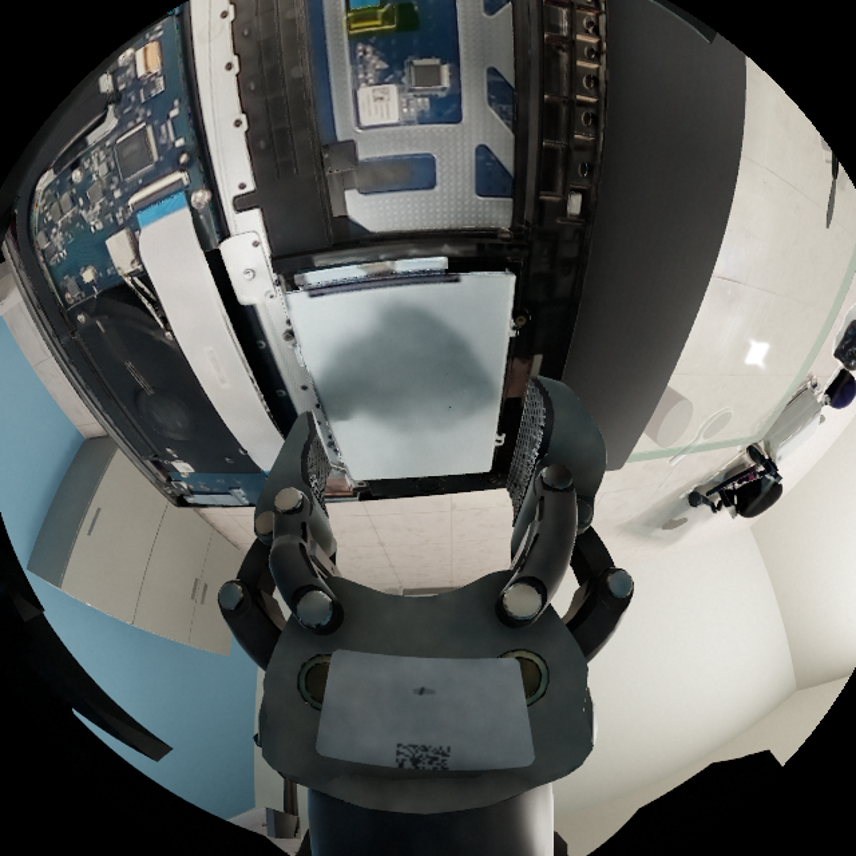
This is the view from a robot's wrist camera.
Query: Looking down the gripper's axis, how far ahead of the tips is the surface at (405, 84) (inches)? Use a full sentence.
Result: Depth-wise, along the approach, the surface at (405, 84) lies in front of the fingers by 0.3 inches.
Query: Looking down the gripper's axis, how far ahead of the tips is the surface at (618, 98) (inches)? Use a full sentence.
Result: Depth-wise, along the approach, the surface at (618, 98) lies in front of the fingers by 0.6 inches.
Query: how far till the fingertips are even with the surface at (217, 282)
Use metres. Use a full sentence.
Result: Projected onto the approach axis, the distance from the fingertips to the surface at (217, 282) comes to 0.006 metres.
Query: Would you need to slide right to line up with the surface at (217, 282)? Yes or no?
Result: no
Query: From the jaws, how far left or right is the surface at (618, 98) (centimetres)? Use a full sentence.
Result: To line the gripper up with the surface at (618, 98), it needs to move 6.4 centimetres right.
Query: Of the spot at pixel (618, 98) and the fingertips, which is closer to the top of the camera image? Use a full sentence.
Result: The spot at pixel (618, 98) is nearer the top of the camera image than the fingertips.
